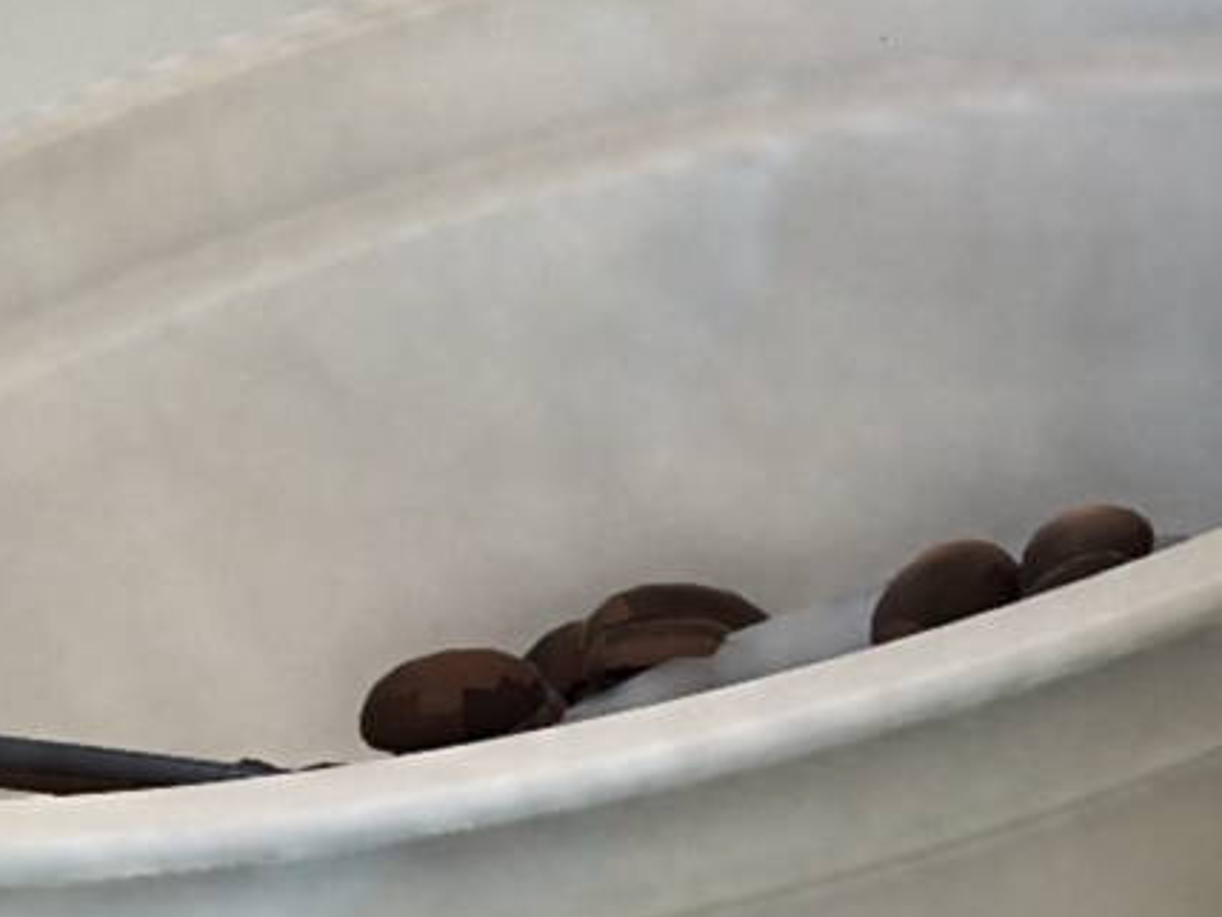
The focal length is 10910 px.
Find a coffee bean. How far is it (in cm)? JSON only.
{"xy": [449, 689], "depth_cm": 65.7}
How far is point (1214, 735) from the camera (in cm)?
55.9
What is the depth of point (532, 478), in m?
0.685
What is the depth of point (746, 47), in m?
0.685
